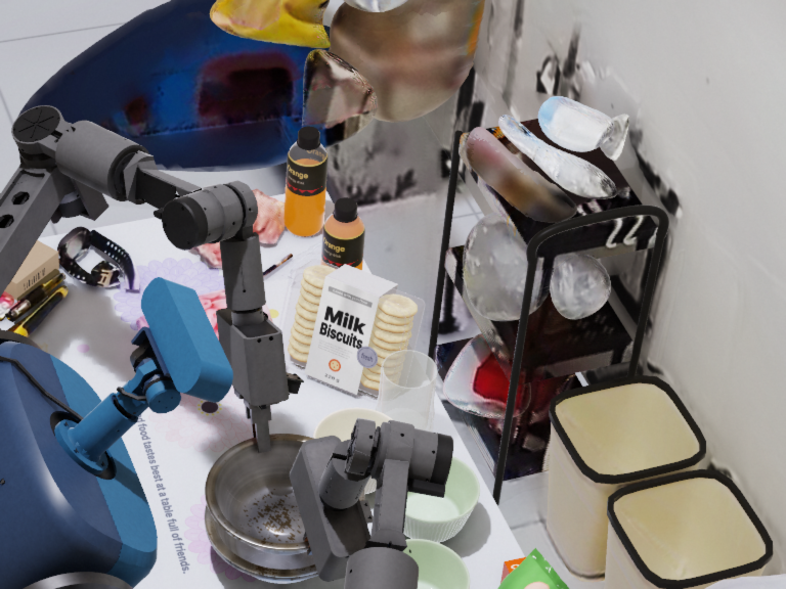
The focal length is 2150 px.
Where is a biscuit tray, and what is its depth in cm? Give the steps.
Location: (328, 323)
Endpoints: (323, 383), (368, 273)
Size in the image = sqrt((368 - 323)^2 + (383 - 273)^2) = 119 px
Real size ≈ 15.6 cm
Distance from the camera = focal length * real size / size in the image = 2150 * 15.6 / 119 = 281.8 cm
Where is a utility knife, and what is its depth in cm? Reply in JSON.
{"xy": [52, 299], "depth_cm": 288.6}
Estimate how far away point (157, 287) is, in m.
2.190
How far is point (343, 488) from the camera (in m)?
2.243
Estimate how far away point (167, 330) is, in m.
2.157
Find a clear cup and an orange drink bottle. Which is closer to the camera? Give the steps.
Clear cup: pixel (403, 393), depth ≈ 266.3 cm
Orange drink bottle: pixel (305, 190), depth ≈ 297.0 cm
Compare the depths: 266.3 < 297.0
Answer: clear cup
